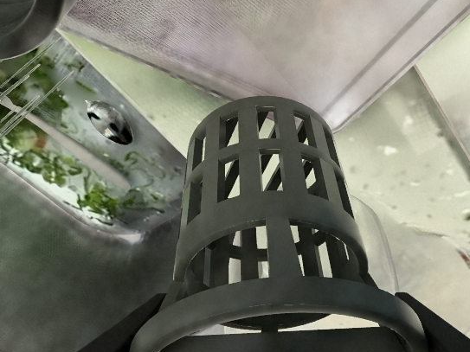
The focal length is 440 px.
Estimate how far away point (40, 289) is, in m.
0.425
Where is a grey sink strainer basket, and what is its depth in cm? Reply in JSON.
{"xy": [301, 297], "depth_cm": 6.7}
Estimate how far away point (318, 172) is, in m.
0.105
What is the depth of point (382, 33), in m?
0.147
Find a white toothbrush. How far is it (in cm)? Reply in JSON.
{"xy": [85, 151], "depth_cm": 42.2}
